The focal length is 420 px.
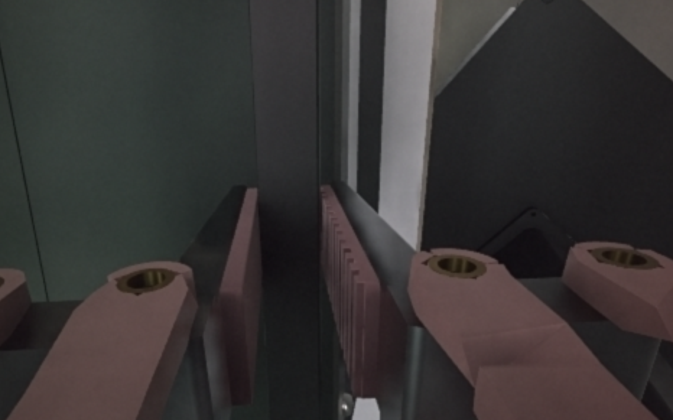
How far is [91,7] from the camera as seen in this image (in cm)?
13.2

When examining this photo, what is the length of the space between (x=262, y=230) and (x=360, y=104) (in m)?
0.182

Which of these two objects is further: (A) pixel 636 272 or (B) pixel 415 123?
(B) pixel 415 123

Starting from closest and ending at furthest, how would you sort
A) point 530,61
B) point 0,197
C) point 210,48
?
point 210,48
point 0,197
point 530,61

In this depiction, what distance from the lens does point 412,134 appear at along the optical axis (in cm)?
29.4

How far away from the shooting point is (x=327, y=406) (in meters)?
0.145

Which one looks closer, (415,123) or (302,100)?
(302,100)

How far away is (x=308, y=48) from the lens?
8.6 centimetres

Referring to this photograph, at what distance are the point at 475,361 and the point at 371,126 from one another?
24.0 centimetres

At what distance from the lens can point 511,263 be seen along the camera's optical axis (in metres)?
0.561

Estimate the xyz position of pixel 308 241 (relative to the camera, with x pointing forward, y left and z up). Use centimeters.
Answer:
(9.6, 0.7, -0.7)

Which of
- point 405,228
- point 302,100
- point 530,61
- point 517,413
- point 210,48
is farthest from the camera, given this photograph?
point 530,61

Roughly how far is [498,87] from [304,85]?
545mm

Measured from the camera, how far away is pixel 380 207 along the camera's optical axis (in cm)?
31.2

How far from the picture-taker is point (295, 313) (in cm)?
10.0

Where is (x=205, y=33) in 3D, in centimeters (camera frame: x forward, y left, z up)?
(12.7, 4.0, 5.3)

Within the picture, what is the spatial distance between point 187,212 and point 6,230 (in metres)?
0.085

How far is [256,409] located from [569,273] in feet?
0.444

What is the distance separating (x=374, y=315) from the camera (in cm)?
5.6

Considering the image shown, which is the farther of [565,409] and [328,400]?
[328,400]

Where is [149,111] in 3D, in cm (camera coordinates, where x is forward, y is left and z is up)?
(13.5, 6.3, 3.3)

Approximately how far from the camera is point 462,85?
1.905 ft

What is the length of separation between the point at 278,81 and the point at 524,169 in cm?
57.1
